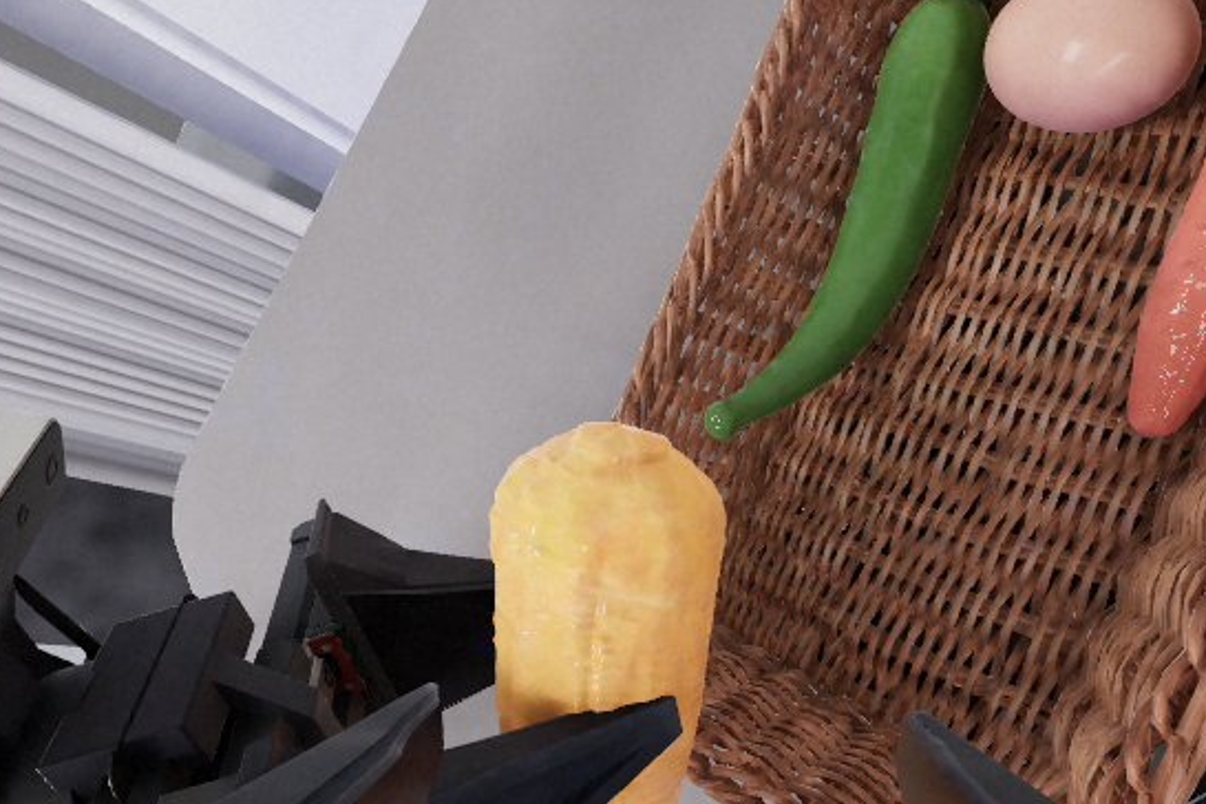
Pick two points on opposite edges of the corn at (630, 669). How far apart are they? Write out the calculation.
Actual size ≈ 4.3 cm
Endpoints: (495, 669), (704, 669)
Size in pixels = 704 - 495 = 209 px
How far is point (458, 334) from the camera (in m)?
0.49
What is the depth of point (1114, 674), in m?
0.21
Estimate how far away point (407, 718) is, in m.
0.12
